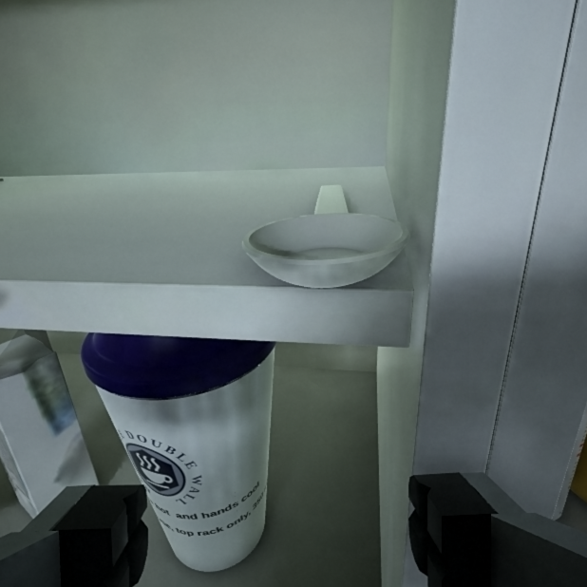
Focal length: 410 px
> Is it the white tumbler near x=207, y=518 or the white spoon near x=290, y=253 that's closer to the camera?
white spoon
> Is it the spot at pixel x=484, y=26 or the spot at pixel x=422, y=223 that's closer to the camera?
spot at pixel x=484, y=26
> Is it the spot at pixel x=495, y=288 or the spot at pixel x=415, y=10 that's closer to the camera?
spot at pixel x=495, y=288
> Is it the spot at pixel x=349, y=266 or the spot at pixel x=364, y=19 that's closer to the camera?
spot at pixel x=349, y=266
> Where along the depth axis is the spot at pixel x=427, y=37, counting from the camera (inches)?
3.7
